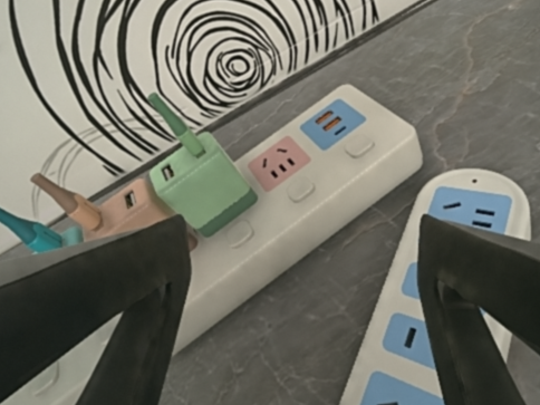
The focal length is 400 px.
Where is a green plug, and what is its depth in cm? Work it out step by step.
Pixel: (224, 190)
Opposite edges: (154, 188), (214, 139)
Size in the image = sqrt((214 - 154)**2 + (188 - 139)**2) = 77 px
True size ~ 4.0 cm
Depth = focal length * true size / size in the image = 400 * 4.0 / 77 = 20.8 cm
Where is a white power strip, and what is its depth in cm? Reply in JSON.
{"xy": [343, 163], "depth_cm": 22.6}
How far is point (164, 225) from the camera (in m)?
0.069
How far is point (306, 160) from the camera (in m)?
0.240
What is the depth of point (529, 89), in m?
0.248
